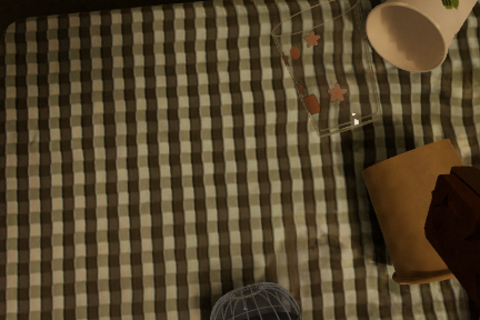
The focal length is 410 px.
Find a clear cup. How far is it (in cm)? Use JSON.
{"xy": [315, 50], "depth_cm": 31.3}
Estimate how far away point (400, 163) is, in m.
0.300
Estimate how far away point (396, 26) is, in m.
0.379
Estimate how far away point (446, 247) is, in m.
0.062
